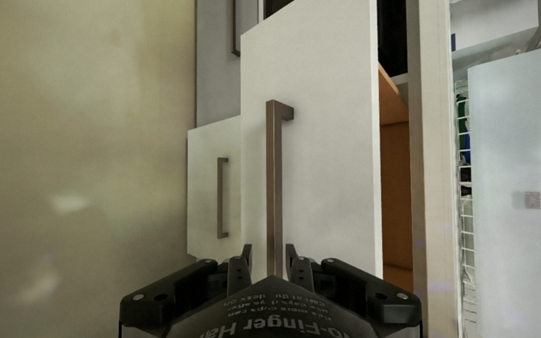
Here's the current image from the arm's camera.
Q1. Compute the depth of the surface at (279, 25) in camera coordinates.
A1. about 9 in

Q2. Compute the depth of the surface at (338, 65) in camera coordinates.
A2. about 8 in

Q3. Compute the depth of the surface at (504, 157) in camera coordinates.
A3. about 17 in

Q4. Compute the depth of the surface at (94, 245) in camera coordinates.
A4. about 26 in

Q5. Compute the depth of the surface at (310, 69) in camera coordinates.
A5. about 8 in

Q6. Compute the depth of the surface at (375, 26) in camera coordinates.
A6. about 7 in

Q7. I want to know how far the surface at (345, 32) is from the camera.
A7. about 8 in

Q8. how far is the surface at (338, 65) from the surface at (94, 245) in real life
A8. about 33 in

